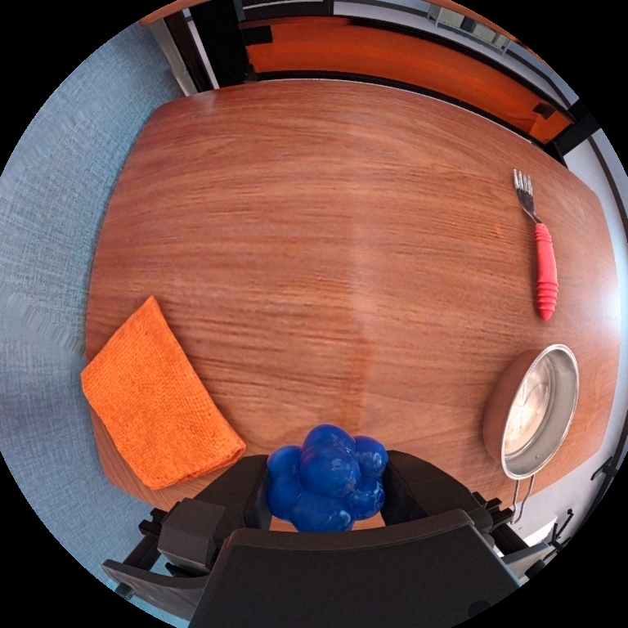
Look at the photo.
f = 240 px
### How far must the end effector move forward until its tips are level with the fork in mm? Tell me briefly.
34 mm.

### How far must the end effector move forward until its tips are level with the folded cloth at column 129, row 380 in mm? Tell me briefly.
40 mm.

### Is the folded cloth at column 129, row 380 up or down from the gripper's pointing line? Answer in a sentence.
It's up.

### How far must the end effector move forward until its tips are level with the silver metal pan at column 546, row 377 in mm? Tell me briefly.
44 mm.

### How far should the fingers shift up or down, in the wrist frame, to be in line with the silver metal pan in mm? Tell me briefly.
Estimate: 13 mm up.

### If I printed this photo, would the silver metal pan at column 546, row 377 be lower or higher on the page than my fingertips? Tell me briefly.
The silver metal pan at column 546, row 377 is higher in the photo.

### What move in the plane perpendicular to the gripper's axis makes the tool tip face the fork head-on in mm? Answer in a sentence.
Move 168 mm right and 81 mm up.

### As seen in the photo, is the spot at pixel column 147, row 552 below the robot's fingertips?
Yes.

